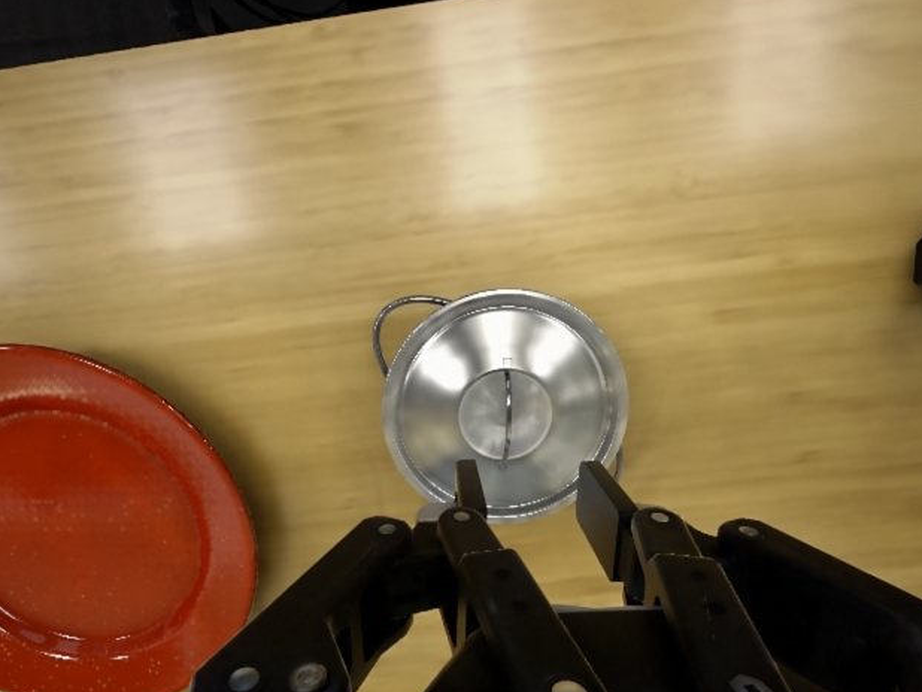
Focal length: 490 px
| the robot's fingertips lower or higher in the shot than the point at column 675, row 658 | higher |
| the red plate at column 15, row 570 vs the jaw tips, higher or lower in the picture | lower |
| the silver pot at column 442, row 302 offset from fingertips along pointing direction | 9.1 cm |
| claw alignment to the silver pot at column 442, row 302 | left: 2.8 cm; up: 5.5 cm |
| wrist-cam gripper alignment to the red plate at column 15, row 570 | left: 31.7 cm; down: 12.9 cm |
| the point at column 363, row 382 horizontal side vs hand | left |
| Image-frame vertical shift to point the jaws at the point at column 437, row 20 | up |
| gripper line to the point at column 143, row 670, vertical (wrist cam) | down: 19.6 cm |
